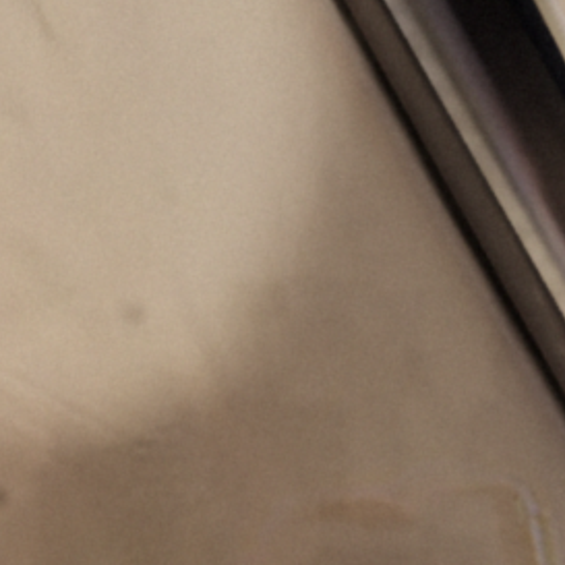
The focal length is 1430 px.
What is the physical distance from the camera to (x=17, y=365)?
0.189 meters

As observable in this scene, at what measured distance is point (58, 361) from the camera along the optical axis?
0.189 meters

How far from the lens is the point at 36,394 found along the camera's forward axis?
18.8 cm

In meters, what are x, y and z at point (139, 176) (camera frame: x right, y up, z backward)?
(-0.019, 0.014, -0.191)

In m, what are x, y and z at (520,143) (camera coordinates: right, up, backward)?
(0.030, 0.017, -0.177)

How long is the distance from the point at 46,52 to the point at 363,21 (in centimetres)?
4.2

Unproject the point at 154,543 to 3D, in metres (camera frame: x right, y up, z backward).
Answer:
(-0.017, -0.034, -0.187)

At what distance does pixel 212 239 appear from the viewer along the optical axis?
19.1 cm

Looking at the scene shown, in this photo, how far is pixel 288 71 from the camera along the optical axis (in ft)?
0.632

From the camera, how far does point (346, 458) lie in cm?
19.0

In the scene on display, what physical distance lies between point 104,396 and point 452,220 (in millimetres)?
52

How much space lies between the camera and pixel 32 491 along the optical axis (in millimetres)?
187

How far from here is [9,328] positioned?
0.189 meters

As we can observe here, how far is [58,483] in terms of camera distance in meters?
0.188
